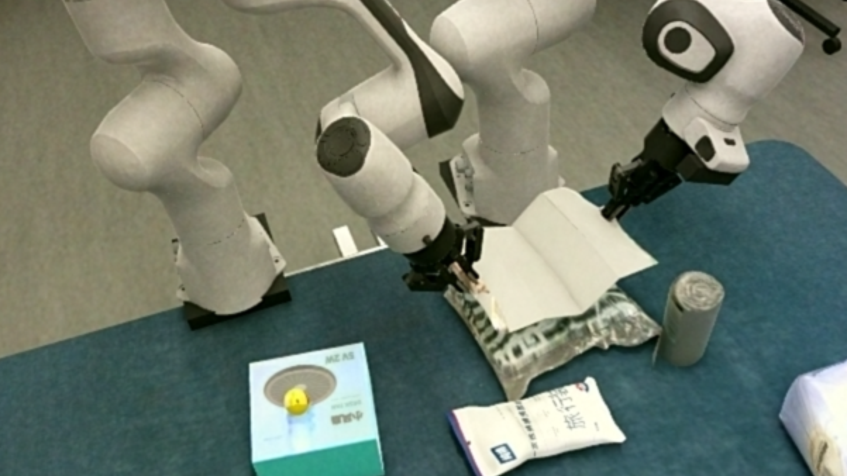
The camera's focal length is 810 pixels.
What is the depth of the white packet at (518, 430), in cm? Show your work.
Real size ≈ 20.0 cm
Edge pixels: (462, 447), (605, 406)
Size in the image = √((605 − 462)² + (447 − 406)²) = 149 px
Distance = focal length × real size ÷ size in the image = 810 × 20.0 ÷ 149 = 108.7 cm
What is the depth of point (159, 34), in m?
0.994
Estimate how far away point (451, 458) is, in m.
1.106
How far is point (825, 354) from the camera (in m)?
1.133
